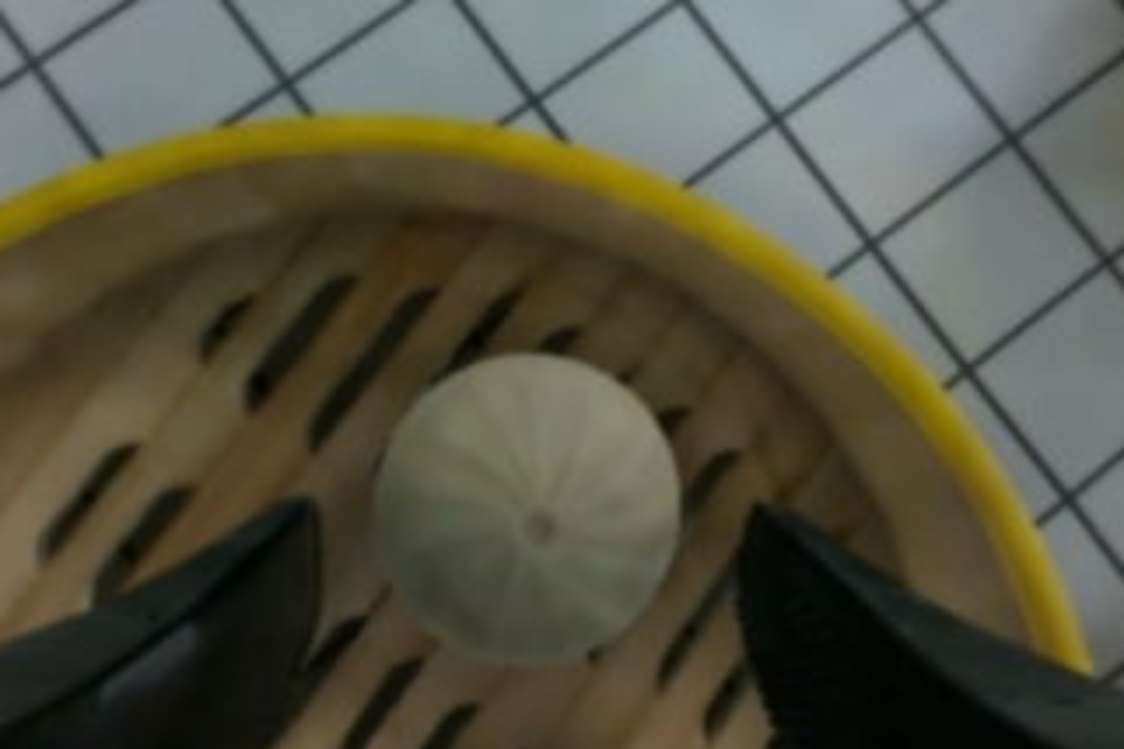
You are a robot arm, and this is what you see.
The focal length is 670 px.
### Jaw opening for the steamed bun at pixel x=467, y=533? Tell me briefly.
Close to 4.8 cm.

